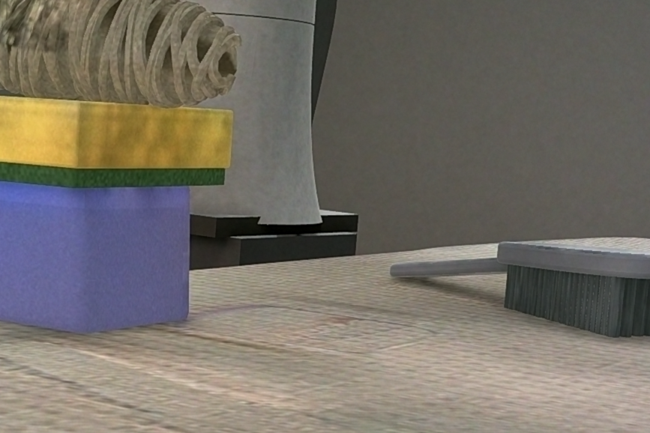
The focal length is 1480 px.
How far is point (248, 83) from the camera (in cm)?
100.3
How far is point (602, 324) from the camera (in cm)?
61.6
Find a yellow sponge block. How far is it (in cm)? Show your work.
Location: (39, 142)
Edges: (76, 187), (82, 101)
Size in the image = sqrt((82 - 76)**2 + (187 - 101)**2) = 86 px
True size ~ 3.0 cm
Distance from the camera = focal length * true size / size in the image = 1480 * 3.0 / 86 = 51.6 cm
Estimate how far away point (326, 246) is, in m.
1.056
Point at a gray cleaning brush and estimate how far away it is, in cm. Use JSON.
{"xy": [602, 279], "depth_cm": 61.7}
